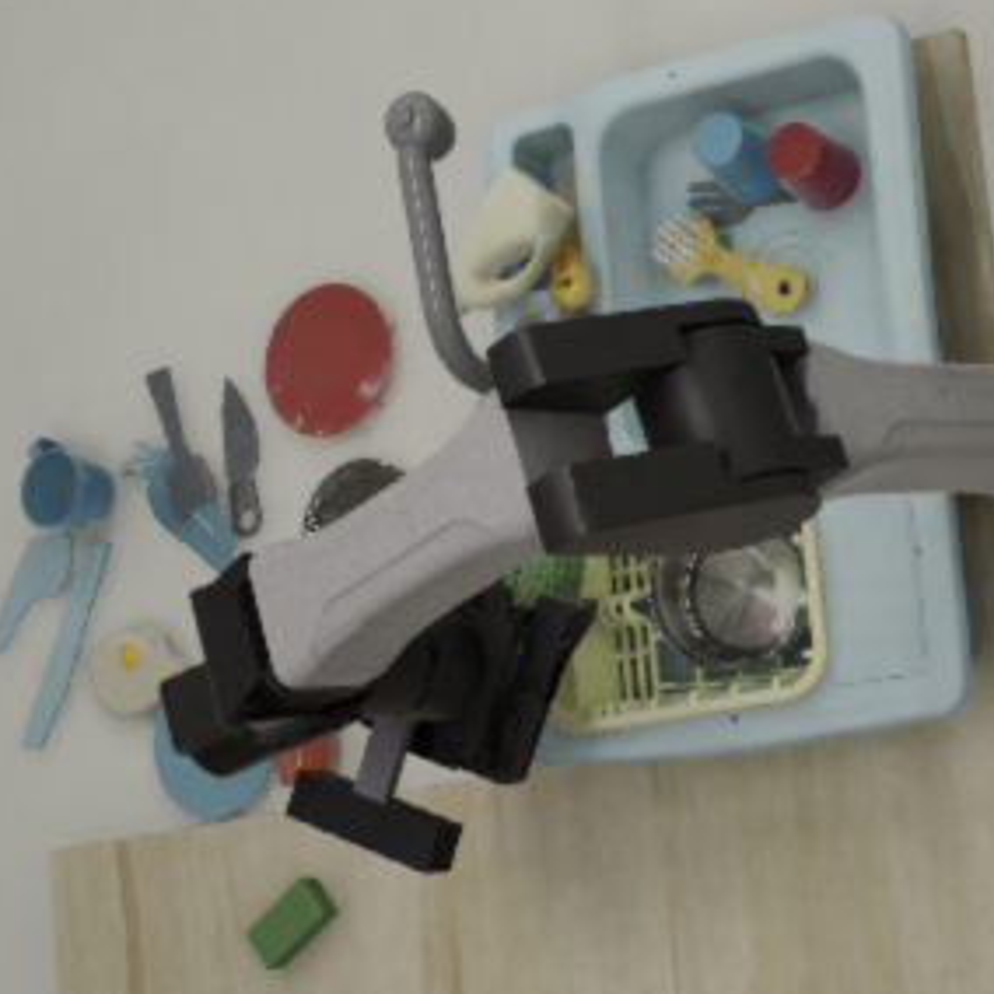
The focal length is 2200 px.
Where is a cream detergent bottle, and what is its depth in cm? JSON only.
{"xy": [512, 218], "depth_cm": 128.3}
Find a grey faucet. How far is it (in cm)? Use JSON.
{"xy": [407, 120], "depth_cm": 111.0}
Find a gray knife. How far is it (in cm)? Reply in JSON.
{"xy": [243, 460], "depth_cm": 151.6}
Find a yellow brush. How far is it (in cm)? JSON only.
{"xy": [701, 246], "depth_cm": 129.7}
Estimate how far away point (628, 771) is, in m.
1.332
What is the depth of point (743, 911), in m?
1.284
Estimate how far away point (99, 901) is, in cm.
151.6
